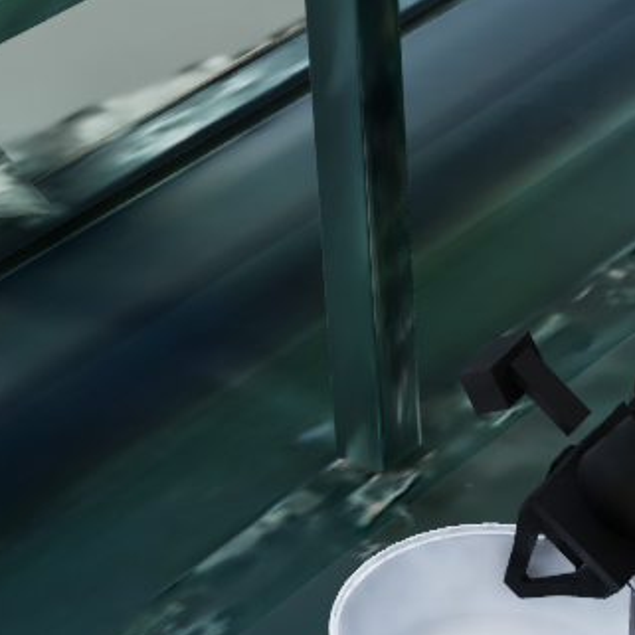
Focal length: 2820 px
Given the green pole located at 364,301 and pixel 351,616, return the one farther from the camera. Format: JSON
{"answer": "green pole located at 364,301"}

Estimate the distance between the camera and pixel 434,455. (in m) No need to be exact. Format: JSON
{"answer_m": 1.8}

I'd like the distance from the camera to pixel 107,479. (in m) No need to be exact. Format: JSON
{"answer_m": 1.8}

